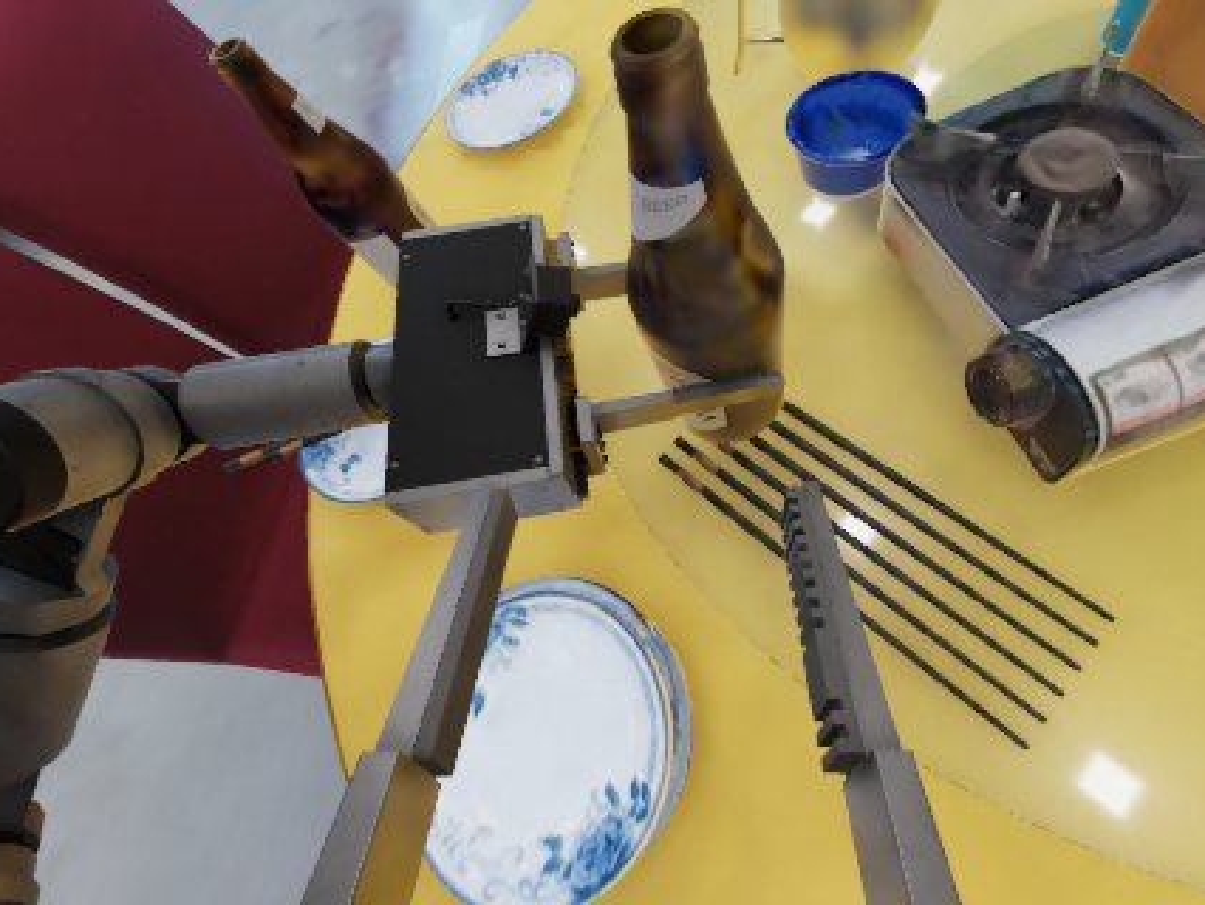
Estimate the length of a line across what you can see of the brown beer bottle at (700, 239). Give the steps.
Physical size ≈ 13.7 cm
Endpoints: (676, 8), (716, 381)
Size in the image = √((716 − 676)² + (381 − 8)²) = 375 px
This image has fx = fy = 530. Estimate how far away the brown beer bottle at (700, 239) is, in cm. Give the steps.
Distance = focal length × physical size ÷ size in the image = 530 × 13.7 ÷ 375 = 19.4 cm
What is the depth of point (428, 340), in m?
0.26
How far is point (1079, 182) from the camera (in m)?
0.30
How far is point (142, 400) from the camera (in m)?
0.24
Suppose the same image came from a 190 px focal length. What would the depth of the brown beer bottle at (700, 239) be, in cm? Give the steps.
Distance = focal length × physical size ÷ size in the image = 190 × 13.7 ÷ 375 = 6.9 cm
